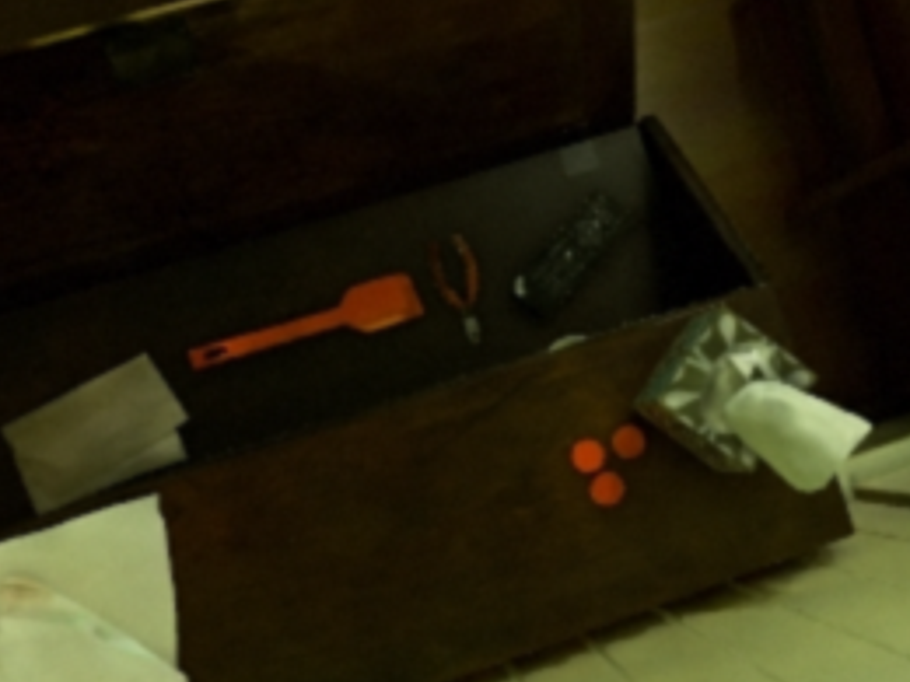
To fit around the folded paper at (92, 442), the fingers should spread 11 cm.
The estimate for the length of the folded paper at (92, 442) is 18 cm.
In terms of distance to the camera, between the spatula and the folded tissue at (61, 676) the larger belongs to the spatula.
